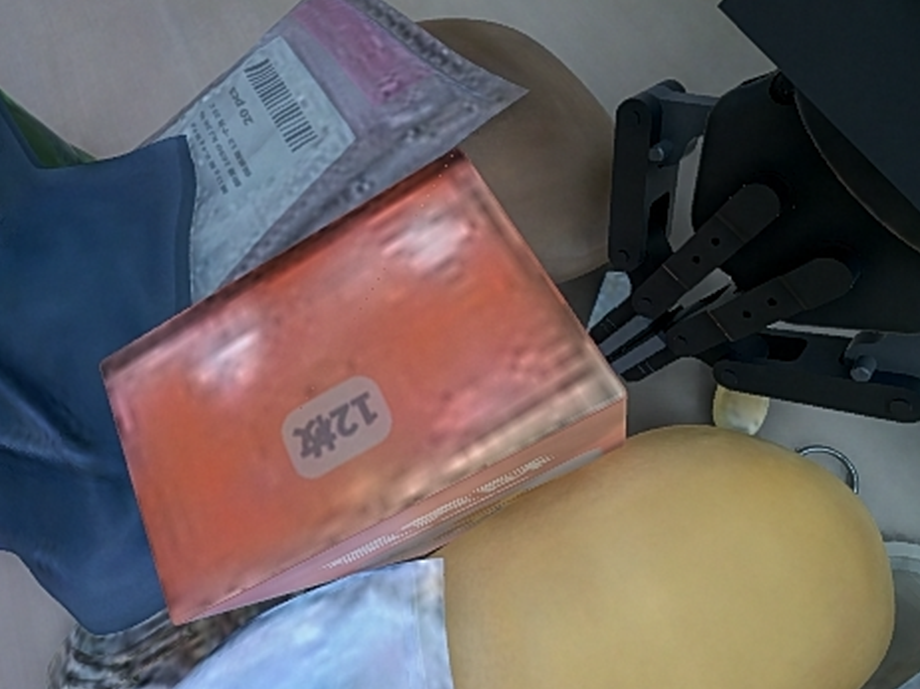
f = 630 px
* **the orange box @ x=269, y=419 width estimate:** 9.6 centimetres
